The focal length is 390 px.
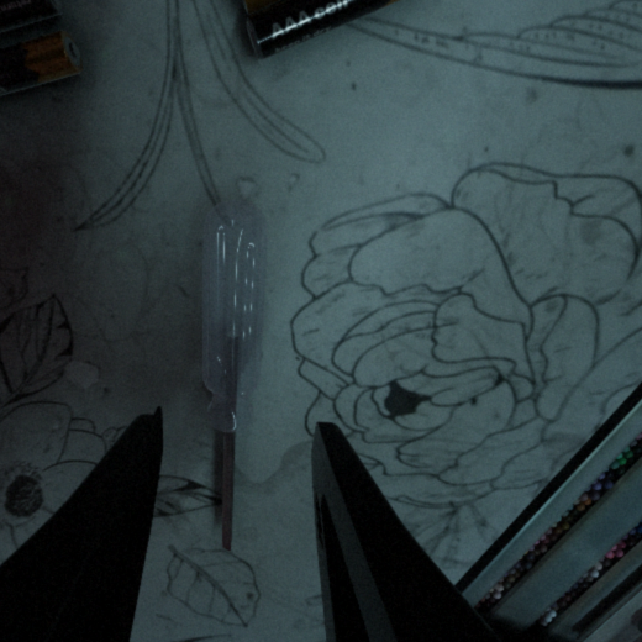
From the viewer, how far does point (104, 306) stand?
0.118 m

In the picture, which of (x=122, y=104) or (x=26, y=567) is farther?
(x=122, y=104)

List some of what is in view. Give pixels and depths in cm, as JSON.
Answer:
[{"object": "screwdriver", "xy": [227, 331], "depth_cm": 11.1}]

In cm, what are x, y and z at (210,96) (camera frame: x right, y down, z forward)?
(-3.2, -6.4, 9.3)

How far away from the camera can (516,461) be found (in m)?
0.181

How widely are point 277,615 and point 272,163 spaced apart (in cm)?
20.3

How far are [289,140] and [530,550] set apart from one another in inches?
7.74

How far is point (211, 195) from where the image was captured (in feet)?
0.350

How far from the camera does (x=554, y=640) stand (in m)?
0.240

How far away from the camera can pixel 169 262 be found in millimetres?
115

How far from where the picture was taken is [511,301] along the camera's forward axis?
0.144 metres

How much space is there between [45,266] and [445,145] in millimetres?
127

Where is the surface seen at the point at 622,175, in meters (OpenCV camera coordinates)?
(0.084, -0.048, 0.128)

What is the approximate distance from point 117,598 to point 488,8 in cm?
15.7

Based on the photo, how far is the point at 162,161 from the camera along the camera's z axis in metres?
0.099

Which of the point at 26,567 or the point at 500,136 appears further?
the point at 500,136

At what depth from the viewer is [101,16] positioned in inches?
3.04
